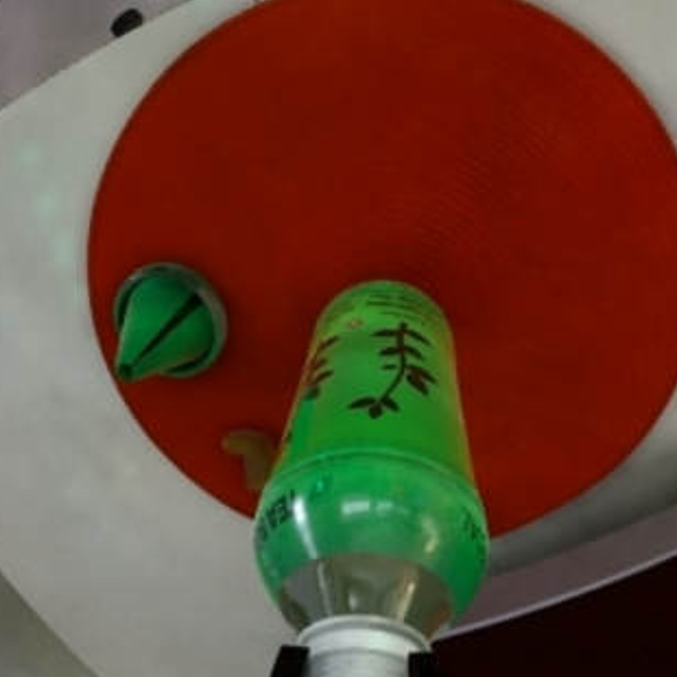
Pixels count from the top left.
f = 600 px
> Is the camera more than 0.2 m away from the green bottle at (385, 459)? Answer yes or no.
no
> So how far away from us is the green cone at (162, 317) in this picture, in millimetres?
314 mm
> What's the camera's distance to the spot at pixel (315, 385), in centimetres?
20.6 cm
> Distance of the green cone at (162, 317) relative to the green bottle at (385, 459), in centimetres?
19.7 cm
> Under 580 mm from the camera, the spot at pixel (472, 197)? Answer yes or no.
yes
